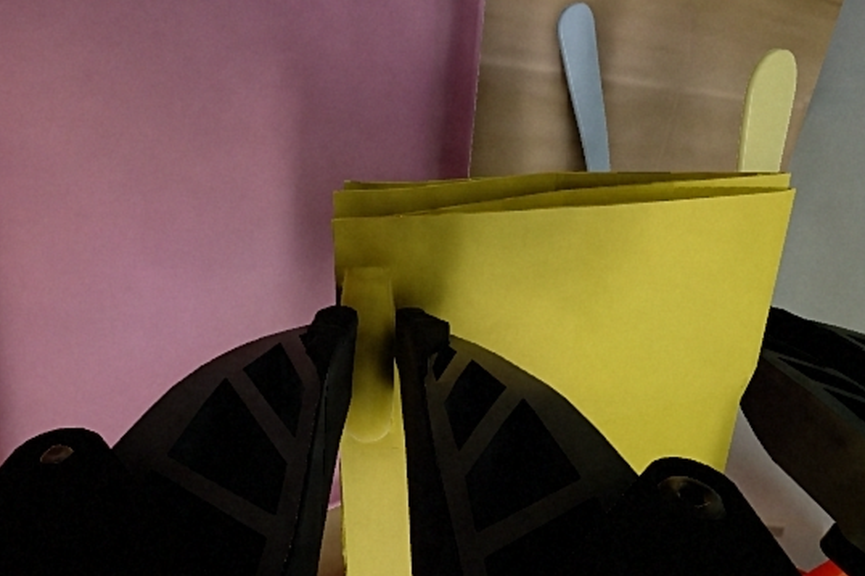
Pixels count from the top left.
Q: What forward distance along the approach axis separates the fingertips from the light blue plastic spoon?
A: 167 millimeters
Q: Would the gripper still be short of the yellow plastic fork @ (772, 94) after advancing 120 millimeters in the direction it points? Write 1 for yes and 0 for no.
A: 0
Q: What's the left-right and up-down distance between where the gripper is pointing and the light blue plastic spoon?
A: right: 84 millimeters and up: 46 millimeters
